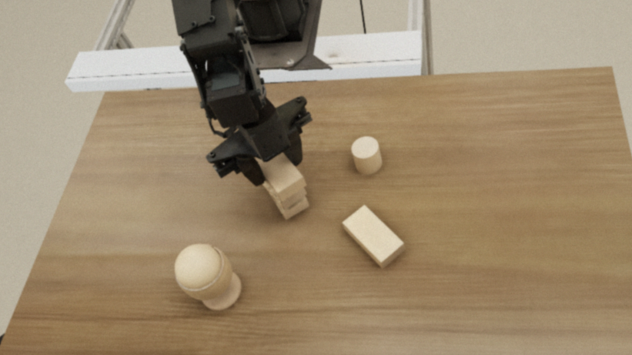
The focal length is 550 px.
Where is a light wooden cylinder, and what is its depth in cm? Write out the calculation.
Position in the image: (368, 158)
Endpoints: (362, 137), (371, 174)
Size in pixels = √((371 - 362)² + (174 - 137)²) = 38 px
Physical size ≈ 4.1 cm
Depth = focal length × physical size / size in pixels = 550 × 4.1 / 38 = 59.3 cm
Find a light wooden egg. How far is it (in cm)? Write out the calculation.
Position in the image: (198, 275)
Endpoints: (174, 266), (220, 266)
Size in pixels = 220 - 174 = 46 px
Physical size ≈ 4.0 cm
Depth = focal length × physical size / size in pixels = 550 × 4.0 / 46 = 47.8 cm
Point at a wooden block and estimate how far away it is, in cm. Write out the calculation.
Position in the image: (379, 250)
Endpoints: (352, 214), (395, 257)
Size in pixels = √((395 - 352)² + (257 - 214)²) = 61 px
Physical size ≈ 6.2 cm
Depth = focal length × physical size / size in pixels = 550 × 6.2 / 61 = 55.9 cm
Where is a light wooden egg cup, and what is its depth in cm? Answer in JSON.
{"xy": [226, 296], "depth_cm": 52.9}
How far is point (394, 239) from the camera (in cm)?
52.5
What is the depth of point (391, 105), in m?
0.64
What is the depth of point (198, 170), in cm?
63.0
